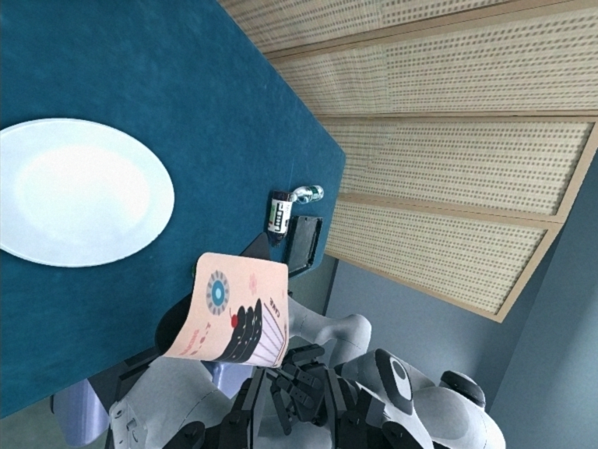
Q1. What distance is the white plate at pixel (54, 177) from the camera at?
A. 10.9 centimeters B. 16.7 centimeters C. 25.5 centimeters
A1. C.

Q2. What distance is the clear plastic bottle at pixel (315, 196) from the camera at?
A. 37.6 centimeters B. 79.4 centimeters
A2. B.

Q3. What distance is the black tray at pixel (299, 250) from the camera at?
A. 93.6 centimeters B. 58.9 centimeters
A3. A.

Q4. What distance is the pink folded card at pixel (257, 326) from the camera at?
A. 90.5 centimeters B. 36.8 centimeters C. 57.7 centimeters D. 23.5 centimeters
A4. D.

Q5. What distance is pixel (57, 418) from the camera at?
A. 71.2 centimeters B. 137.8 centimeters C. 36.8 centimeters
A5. A.

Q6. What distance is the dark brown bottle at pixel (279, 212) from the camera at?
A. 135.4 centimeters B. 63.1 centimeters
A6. B.

